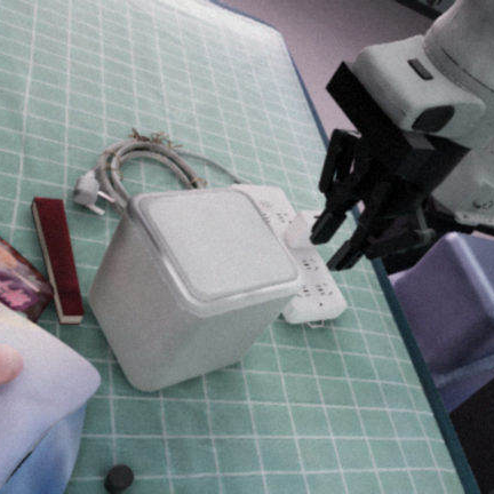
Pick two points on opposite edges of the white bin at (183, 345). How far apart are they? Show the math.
Physical size ≈ 17.2 cm
Edge pixels: (92, 280), (245, 354)
Apparent size = √((245 - 92)² + (354 - 280)²) = 170 px
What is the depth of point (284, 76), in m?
1.24
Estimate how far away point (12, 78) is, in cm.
80.3
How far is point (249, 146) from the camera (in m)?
1.00
